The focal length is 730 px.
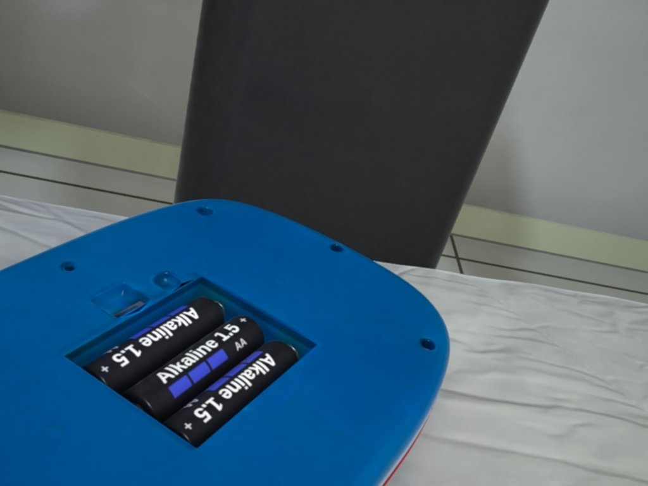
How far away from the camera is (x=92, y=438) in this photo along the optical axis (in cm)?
17.1

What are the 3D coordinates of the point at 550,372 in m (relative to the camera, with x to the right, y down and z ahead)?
(0.090, 0.051, 0.290)

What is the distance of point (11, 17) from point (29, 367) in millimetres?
1259

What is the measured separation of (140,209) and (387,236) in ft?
3.315

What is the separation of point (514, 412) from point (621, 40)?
1.244m

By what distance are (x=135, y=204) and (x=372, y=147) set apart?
105.0 cm

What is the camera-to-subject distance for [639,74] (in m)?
1.372

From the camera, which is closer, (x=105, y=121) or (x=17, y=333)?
(x=17, y=333)

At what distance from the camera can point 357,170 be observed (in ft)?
1.378

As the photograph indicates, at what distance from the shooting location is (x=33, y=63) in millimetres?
1324

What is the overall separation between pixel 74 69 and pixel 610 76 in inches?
39.20

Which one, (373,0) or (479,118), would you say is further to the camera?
(479,118)

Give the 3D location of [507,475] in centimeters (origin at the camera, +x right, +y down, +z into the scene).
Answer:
(6.0, 7.6, 23.8)

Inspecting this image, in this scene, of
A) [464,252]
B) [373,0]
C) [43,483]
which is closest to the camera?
[43,483]

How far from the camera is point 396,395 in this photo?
20.9 centimetres

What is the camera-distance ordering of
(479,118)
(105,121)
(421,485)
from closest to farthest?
(421,485)
(479,118)
(105,121)

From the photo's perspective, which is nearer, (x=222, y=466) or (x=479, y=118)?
(x=222, y=466)

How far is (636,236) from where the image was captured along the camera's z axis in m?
1.603

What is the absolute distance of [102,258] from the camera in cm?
23.2

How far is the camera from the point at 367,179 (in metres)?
0.424

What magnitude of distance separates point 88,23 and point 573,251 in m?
1.096

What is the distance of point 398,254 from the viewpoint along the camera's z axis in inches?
18.02

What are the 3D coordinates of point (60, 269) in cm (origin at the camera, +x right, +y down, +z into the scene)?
(-8.0, 0.8, 22.2)
